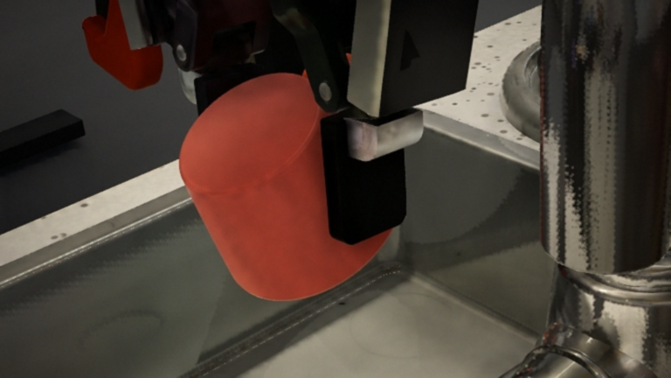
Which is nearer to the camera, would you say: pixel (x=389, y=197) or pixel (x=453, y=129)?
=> pixel (x=389, y=197)
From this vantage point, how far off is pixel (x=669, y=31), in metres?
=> 0.151
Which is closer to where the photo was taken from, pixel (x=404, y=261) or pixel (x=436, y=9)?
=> pixel (x=436, y=9)
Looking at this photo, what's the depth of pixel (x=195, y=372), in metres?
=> 0.466
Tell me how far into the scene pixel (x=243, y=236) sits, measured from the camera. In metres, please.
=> 0.322
